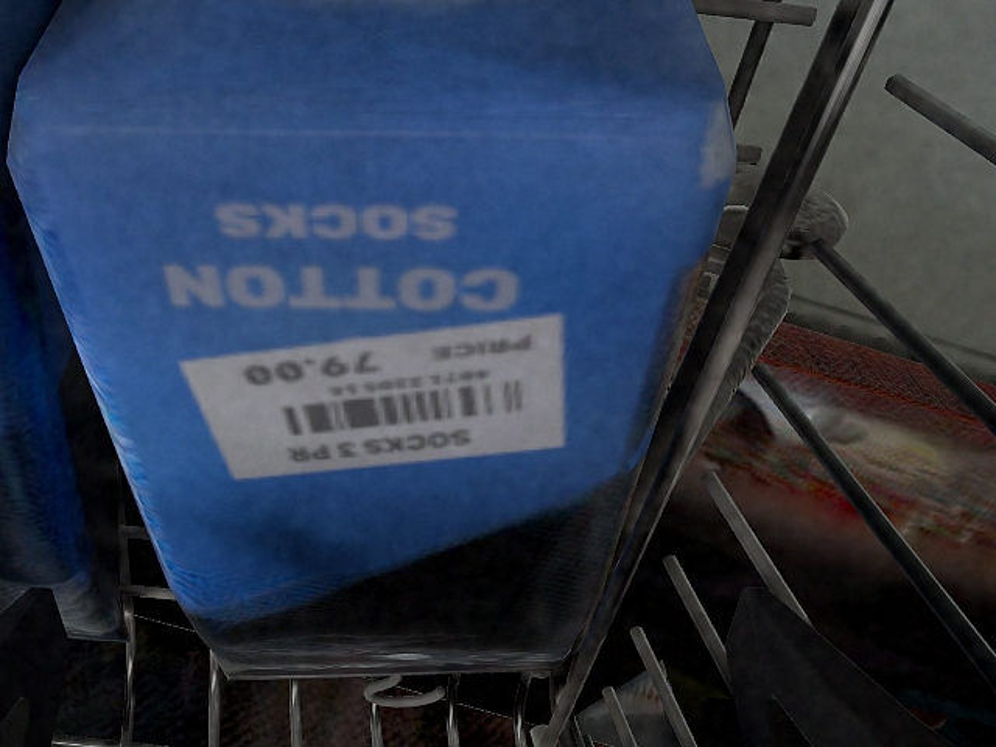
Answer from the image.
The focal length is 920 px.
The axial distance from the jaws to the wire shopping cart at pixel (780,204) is 0.043 metres.
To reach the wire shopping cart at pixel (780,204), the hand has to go right.
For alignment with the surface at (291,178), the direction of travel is left.
